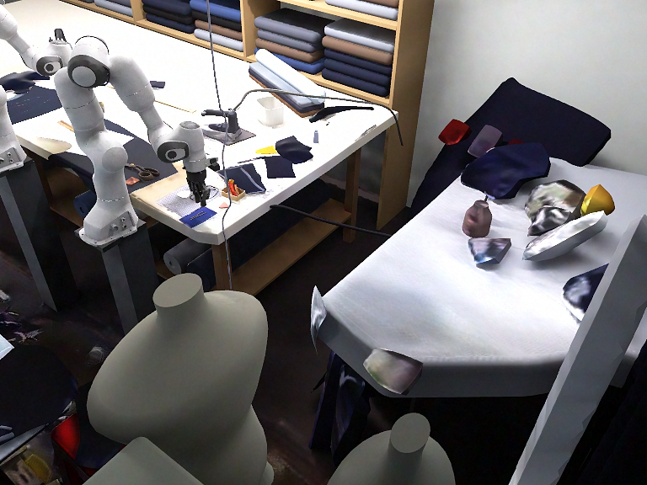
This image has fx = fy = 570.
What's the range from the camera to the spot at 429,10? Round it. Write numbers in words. Three hundred five centimetres
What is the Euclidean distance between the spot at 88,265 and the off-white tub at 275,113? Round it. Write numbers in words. One hundred forty-six centimetres
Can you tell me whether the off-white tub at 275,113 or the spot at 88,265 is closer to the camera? The off-white tub at 275,113
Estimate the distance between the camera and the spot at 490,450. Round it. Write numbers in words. Two hundred forty-eight centimetres
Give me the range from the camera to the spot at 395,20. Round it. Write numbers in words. Two hundred ninety-three centimetres
